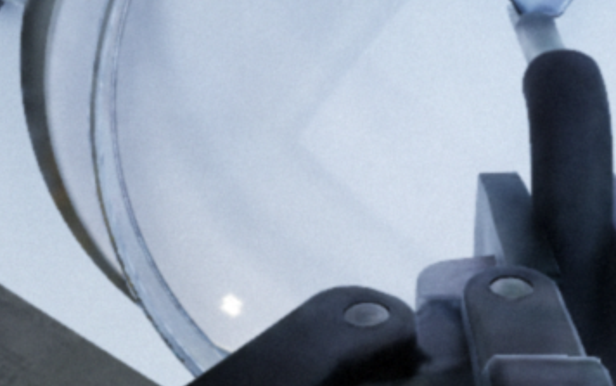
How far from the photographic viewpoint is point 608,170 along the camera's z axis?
145mm

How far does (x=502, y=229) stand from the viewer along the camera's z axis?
0.143 m

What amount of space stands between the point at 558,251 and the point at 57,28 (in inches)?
5.08

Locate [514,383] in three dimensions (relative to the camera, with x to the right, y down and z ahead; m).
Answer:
(0.020, 0.018, 0.096)

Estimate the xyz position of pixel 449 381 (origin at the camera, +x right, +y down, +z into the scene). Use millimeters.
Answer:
(16, 22, 117)

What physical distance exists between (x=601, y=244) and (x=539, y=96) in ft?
0.077

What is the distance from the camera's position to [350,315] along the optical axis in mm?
118

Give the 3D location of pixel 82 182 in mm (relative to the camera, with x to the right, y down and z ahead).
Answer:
(-52, -2, 240)

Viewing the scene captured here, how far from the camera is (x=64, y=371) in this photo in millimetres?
1107

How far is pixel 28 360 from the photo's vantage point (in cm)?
110.4

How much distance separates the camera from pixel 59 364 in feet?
3.622

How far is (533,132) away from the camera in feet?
0.486

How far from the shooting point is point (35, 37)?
23.5 cm

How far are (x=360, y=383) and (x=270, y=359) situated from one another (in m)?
0.010

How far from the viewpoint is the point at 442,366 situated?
11.7 centimetres

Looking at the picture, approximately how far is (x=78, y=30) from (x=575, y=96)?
12.1 cm
